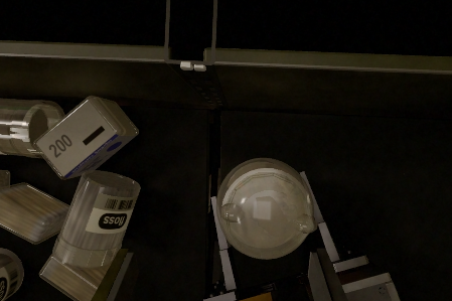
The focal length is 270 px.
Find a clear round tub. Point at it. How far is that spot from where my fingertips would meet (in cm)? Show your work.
Where the fingertips would meet: at (223, 261), depth ≈ 12.4 cm
Clear round tub: at (97, 227), depth ≈ 25.8 cm
Ahead = object depth − fingertip depth = 25.8 − 12.4 = 13.4 cm
Right of the fingertips ≈ -12.9 cm
Down from the fingertips ≈ 3.1 cm
Straight-line distance = √(ahead² + right² + down²) = √(13.4² + (-12.9)² + 3.1²) = 18.9 cm
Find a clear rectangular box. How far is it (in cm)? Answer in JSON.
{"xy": [34, 222], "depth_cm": 26.7}
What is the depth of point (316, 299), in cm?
11.2
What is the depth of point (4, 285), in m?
0.288
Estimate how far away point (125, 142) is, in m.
0.301
